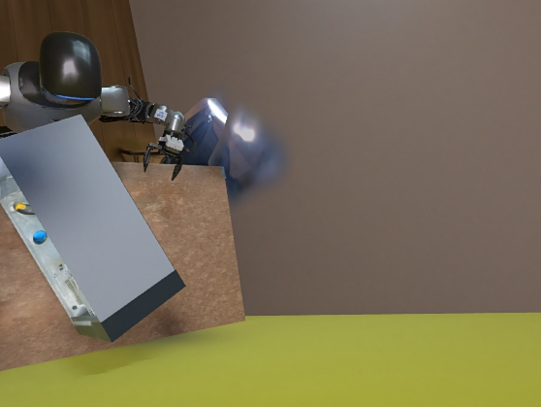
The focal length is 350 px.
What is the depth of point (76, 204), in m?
0.692
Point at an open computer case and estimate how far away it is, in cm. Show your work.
Location: (90, 221)
Edges: (25, 131), (139, 321)
Size in the image = sqrt((139 - 25)^2 + (321 - 131)^2) = 222 px
Physical size ≈ 43.1 cm
Distance from the camera = focal length * physical size / size in the image = 350 * 43.1 / 222 = 68.0 cm
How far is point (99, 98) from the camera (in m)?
0.876
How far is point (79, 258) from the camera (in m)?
0.665
